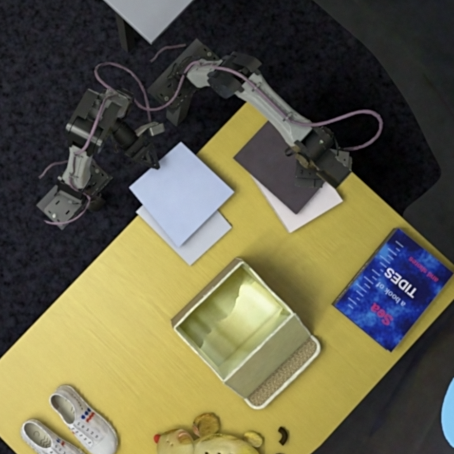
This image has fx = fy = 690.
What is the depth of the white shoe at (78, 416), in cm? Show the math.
True size ≈ 23.7 cm
Endpoints: (54, 392), (114, 452)
Size in the image = √((114 − 54)² + (452 − 392)²) = 85 px
Distance from the camera = focal length × true size ÷ size in the image = 690 × 23.7 ÷ 85 = 192.4 cm
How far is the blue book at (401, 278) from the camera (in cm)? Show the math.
True size ≈ 28.1 cm
Endpoints: (360, 329), (425, 249)
Size in the image = √((425 − 360)² + (329 − 249)²) = 103 px
Distance from the camera = focal length × true size ÷ size in the image = 690 × 28.1 ÷ 103 = 188.2 cm
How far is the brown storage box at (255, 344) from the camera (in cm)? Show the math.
True size ≈ 36.0 cm
Endpoints: (202, 289), (291, 381)
Size in the image = √((291 − 202)² + (381 − 289)²) = 128 px
Distance from the camera = focal length × true size ÷ size in the image = 690 × 36.0 ÷ 128 = 194.1 cm
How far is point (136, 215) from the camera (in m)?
2.71
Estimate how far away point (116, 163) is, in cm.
272.3
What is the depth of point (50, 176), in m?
2.73
